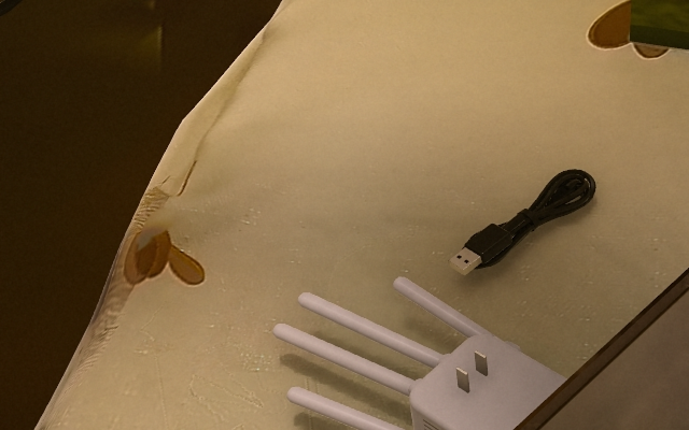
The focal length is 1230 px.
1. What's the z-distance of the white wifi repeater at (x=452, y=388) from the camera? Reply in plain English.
From the viewpoint of this photo, the white wifi repeater at (x=452, y=388) is 55.5cm away.
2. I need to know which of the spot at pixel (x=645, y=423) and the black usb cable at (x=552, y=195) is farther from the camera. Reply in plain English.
Of the spot at pixel (x=645, y=423) and the black usb cable at (x=552, y=195), the one with the larger depth is the black usb cable at (x=552, y=195).
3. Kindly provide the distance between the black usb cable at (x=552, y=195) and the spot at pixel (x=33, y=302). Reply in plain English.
The actual distance between the black usb cable at (x=552, y=195) and the spot at pixel (x=33, y=302) is close to 97.3cm.
